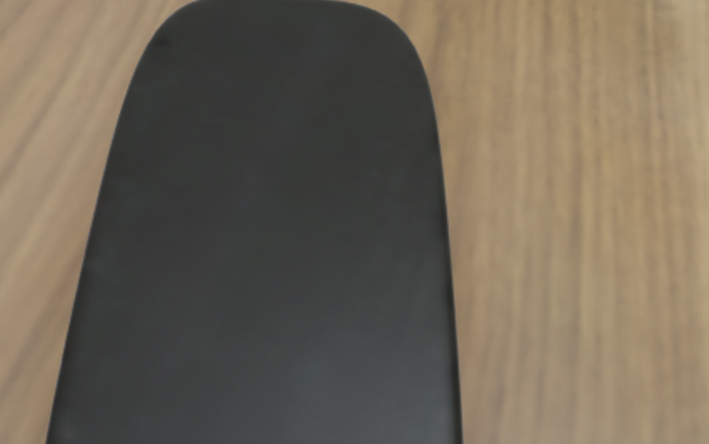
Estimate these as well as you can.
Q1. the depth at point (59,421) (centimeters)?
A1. approx. 14.8 cm

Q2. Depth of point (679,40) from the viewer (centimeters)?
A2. approx. 26.9 cm

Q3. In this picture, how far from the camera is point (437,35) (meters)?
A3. approx. 0.266 m

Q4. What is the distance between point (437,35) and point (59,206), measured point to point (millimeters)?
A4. approx. 107 mm

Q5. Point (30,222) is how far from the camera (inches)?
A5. approx. 8.5 in

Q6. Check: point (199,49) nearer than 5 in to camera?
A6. no

